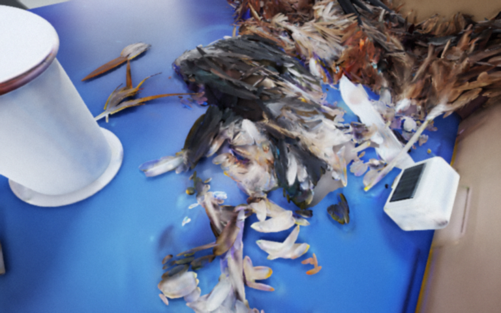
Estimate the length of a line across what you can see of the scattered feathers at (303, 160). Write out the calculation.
Physical span ≈ 12.5 cm
Edges: (287, 111), (318, 202)
Apparent span = √((318 − 287)² + (202 − 111)²) = 96 px
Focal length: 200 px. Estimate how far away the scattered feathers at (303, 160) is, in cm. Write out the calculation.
Distance = focal length × physical span / apparent span = 200 × 12.5 / 96 = 26.0 cm
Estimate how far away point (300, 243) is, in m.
0.198
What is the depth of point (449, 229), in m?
0.221
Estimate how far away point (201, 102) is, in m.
0.276
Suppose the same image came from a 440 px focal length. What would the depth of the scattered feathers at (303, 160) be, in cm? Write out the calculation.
Distance = focal length × physical span / apparent span = 440 × 12.5 / 96 = 57.3 cm
